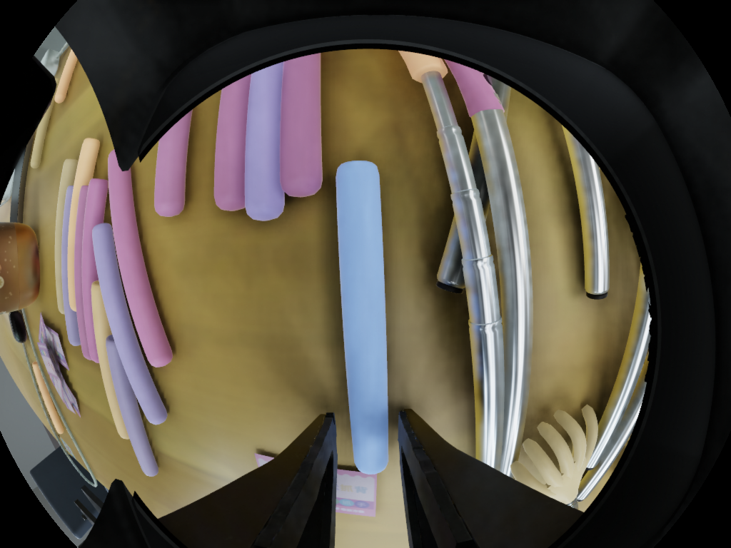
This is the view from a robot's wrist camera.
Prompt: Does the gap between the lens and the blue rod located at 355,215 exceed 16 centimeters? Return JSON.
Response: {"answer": false}

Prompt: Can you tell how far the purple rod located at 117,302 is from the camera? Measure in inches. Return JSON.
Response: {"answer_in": 3.7}

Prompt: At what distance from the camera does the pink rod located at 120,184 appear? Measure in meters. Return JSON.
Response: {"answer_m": 0.086}

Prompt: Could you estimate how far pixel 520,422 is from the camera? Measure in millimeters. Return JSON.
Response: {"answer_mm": 72}

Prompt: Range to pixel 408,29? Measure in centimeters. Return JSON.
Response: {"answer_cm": 1.2}

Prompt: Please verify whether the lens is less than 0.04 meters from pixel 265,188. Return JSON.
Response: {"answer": false}

